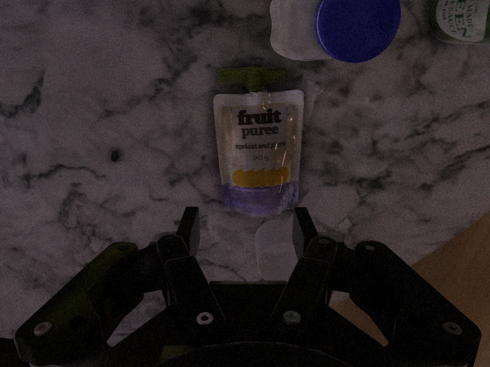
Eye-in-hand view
* **gap fingertips pixel (6, 340):** 17.3 in
* **the small plastic packet at (247, 160) offset from the gripper tips along pointing direction:** 4.4 in
* **pixel (281, 26) horizontal offset from tool tip:** right: 0.8 in
* **forward fingertip travel left to pixel (206, 221):** 5.5 in
* **pixel (281, 26) approach depth from the jaw tips:** 1.9 in
